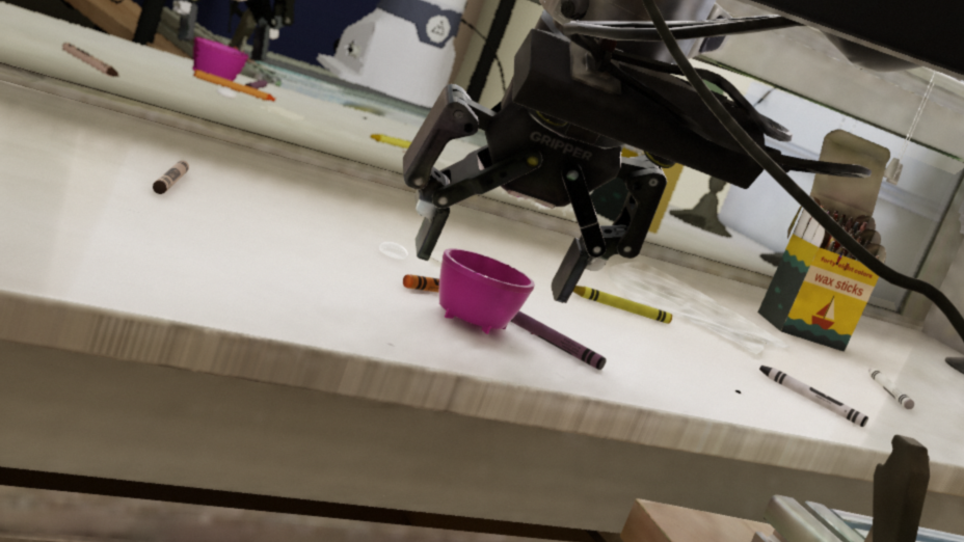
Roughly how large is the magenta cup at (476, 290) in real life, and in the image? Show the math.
Real size: about 5.3 cm
Opposite edges: (439, 275), (520, 308)
Size in the image = sqrt((520 - 439)^2 + (308 - 275)^2) = 87 px
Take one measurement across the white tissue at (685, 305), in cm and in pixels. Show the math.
Real size: about 15.9 cm
Opposite edges: (609, 267), (764, 344)
Size in the image = sqrt((764 - 609)^2 + (344 - 267)^2) = 173 px
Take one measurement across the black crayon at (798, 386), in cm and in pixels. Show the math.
Real size: about 8.9 cm
Opposite edges: (760, 366), (866, 422)
Size in the image = sqrt((866 - 760)^2 + (422 - 366)^2) = 120 px
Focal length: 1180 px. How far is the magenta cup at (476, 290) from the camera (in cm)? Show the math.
Distance from the camera = focal length * real size / size in the image = 1180 * 5.3 / 87 = 71.9 cm
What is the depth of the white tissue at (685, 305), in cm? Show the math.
Distance from the camera = focal length * real size / size in the image = 1180 * 15.9 / 173 = 108.5 cm
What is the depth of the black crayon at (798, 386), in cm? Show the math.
Distance from the camera = focal length * real size / size in the image = 1180 * 8.9 / 120 = 87.5 cm
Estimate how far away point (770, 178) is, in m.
1.26
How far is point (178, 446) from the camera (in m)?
0.59
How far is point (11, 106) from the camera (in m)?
0.82
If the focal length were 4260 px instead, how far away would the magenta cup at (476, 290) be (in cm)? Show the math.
Distance from the camera = focal length * real size / size in the image = 4260 * 5.3 / 87 = 259.5 cm
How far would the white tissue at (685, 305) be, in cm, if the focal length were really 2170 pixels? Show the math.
Distance from the camera = focal length * real size / size in the image = 2170 * 15.9 / 173 = 199.4 cm
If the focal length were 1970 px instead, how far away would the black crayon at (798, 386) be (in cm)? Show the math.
Distance from the camera = focal length * real size / size in the image = 1970 * 8.9 / 120 = 146.1 cm
